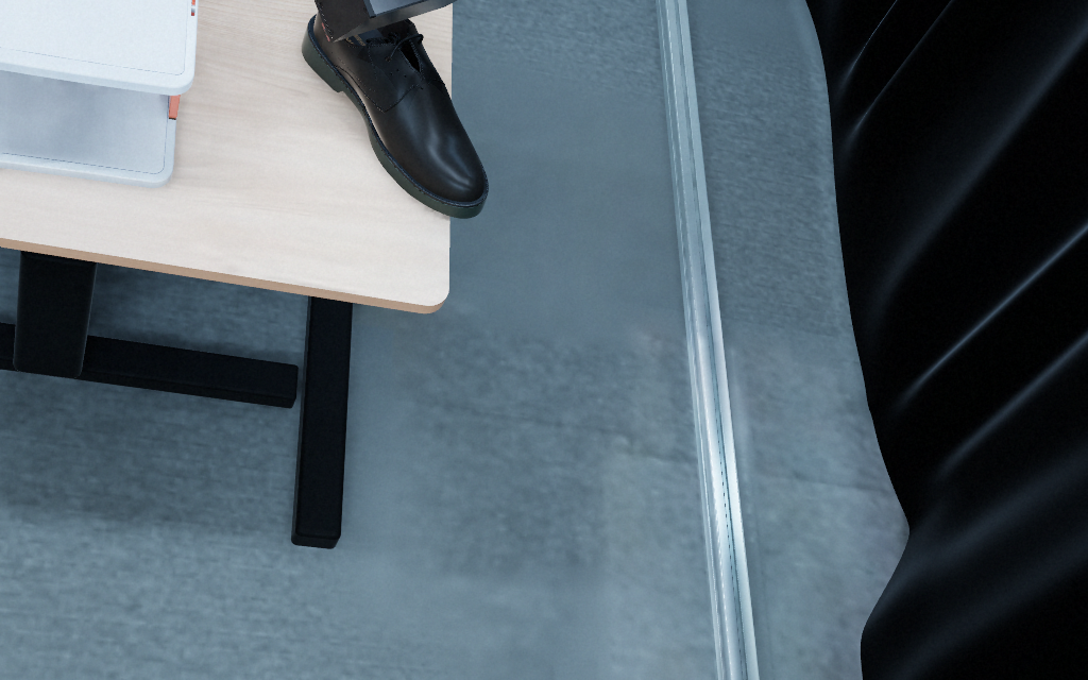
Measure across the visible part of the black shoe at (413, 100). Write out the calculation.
Physical span ≈ 10.0 cm
Edge pixels: (368, 134), (441, 80)
Apparent span = √((441 − 368)² + (134 − 80)²) = 91 px
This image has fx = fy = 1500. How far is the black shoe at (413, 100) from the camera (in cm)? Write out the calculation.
Distance = focal length × physical span ÷ apparent span = 1500 × 10.0 ÷ 91 = 164.8 cm
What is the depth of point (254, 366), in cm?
220.1
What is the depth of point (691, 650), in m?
2.243
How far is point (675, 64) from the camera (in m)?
2.808
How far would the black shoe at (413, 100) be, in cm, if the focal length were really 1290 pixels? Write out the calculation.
Distance = focal length × physical span ÷ apparent span = 1290 × 10.0 ÷ 91 = 141.8 cm
